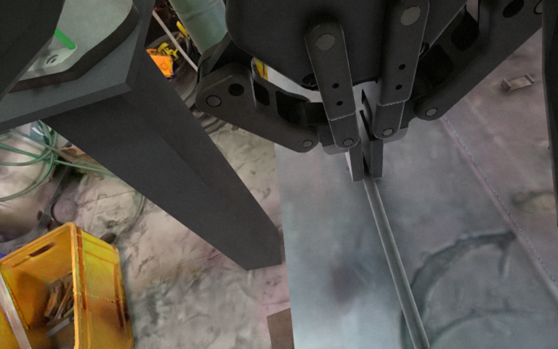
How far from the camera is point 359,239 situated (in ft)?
0.584

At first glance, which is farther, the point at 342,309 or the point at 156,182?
the point at 156,182

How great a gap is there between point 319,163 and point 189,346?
40.56 inches

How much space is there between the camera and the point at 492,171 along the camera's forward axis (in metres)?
0.177

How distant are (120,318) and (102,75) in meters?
1.012

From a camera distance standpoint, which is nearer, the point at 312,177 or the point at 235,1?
the point at 235,1

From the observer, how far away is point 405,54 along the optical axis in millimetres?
101

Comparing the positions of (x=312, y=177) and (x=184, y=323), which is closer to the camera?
(x=312, y=177)

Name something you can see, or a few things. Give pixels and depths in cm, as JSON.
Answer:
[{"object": "thin metal rod", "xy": [402, 285], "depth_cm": 13.9}]

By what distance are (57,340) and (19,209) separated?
1.709 feet

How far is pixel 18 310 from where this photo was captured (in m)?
1.056

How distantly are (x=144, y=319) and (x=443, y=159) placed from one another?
1.205 meters

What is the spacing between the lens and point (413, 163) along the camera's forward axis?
0.194 m

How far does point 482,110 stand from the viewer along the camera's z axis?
199 millimetres

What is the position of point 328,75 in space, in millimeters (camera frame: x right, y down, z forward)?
(17, -34, 104)

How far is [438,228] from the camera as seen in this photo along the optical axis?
16.9cm

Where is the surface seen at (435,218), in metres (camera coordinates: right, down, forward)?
(0.089, 0.025, 0.172)

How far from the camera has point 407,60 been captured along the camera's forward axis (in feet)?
0.336
